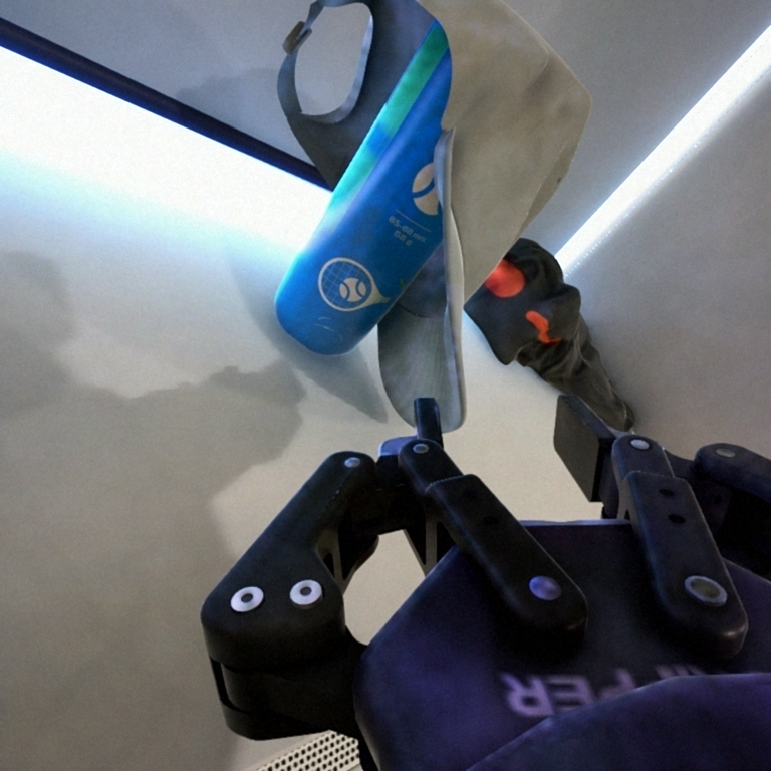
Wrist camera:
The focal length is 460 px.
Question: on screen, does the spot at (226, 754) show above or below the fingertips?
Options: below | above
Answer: below

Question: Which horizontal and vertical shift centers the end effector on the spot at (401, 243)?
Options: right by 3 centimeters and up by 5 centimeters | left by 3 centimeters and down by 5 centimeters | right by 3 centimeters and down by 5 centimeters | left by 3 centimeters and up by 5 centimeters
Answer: left by 3 centimeters and up by 5 centimeters

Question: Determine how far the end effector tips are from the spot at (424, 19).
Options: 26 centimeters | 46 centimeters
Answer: 26 centimeters

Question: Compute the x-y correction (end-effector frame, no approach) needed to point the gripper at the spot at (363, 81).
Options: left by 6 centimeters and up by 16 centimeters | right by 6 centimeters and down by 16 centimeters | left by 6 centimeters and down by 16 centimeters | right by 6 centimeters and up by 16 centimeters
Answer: left by 6 centimeters and up by 16 centimeters

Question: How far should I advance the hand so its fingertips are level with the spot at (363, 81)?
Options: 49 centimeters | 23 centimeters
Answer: 23 centimeters

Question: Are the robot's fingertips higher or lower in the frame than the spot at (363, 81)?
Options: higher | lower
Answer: lower

